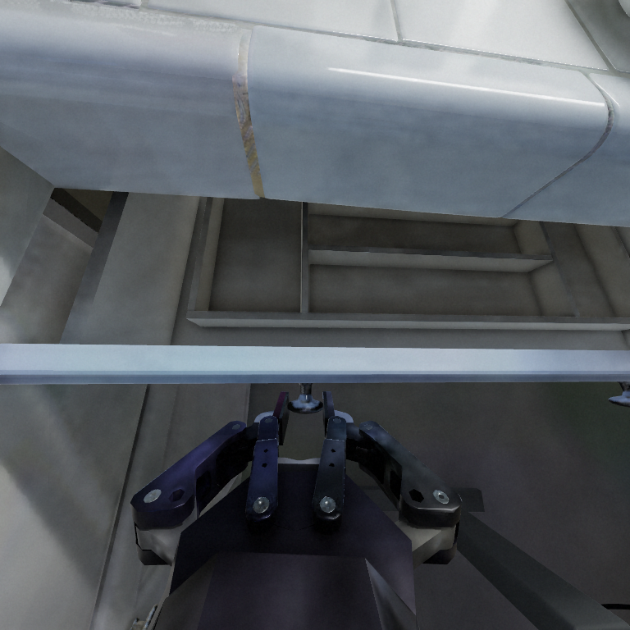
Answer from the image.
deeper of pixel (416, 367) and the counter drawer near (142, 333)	The counter drawer near (142, 333)
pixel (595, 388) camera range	105 cm
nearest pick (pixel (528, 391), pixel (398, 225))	Pixel (398, 225)
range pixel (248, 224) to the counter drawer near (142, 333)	17 cm
